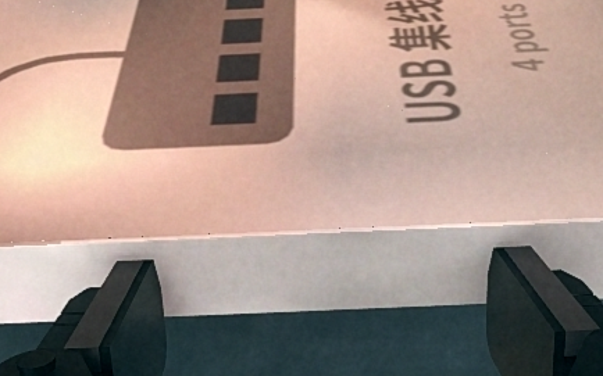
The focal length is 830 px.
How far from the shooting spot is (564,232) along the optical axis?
146 mm

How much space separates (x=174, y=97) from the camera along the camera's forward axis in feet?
0.578

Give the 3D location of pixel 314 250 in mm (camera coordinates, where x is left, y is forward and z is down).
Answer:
(-2, 149, 11)

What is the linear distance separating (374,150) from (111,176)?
5.1cm

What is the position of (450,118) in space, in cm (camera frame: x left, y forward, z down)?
(-3.0, 16.6, -1.4)

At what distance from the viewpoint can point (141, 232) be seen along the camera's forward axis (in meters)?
0.148

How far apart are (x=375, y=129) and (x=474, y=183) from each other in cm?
2.4

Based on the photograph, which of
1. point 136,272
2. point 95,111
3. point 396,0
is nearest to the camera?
point 136,272

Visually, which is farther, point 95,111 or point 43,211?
point 95,111

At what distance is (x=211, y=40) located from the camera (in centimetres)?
19.1

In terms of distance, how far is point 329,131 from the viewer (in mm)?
166

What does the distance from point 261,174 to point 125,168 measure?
27mm

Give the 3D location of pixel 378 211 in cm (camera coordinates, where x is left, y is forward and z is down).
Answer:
(-1.4, 14.9, 0.4)

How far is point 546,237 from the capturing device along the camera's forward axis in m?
0.147

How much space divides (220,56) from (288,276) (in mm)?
58

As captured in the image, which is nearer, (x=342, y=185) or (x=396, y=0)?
(x=342, y=185)

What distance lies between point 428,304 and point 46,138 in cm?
8.3

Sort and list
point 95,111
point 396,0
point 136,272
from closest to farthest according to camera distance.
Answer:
1. point 136,272
2. point 95,111
3. point 396,0

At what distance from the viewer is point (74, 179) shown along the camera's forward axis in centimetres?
15.9

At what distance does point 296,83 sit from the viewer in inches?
6.98

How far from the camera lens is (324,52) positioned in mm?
185

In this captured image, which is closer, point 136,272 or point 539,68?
point 136,272

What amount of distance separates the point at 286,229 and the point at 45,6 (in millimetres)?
99
